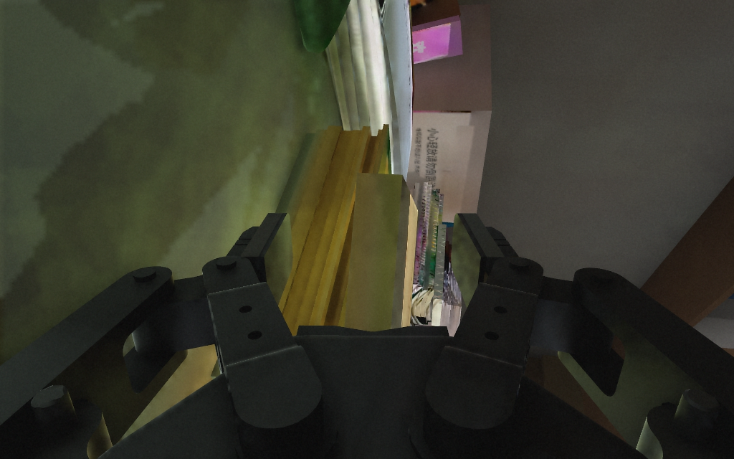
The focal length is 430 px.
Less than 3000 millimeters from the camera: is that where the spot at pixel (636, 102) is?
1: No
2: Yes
2
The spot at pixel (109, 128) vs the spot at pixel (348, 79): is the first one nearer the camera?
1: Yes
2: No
1
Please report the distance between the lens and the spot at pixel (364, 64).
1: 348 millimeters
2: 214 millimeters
1
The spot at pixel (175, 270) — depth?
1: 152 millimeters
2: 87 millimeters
1
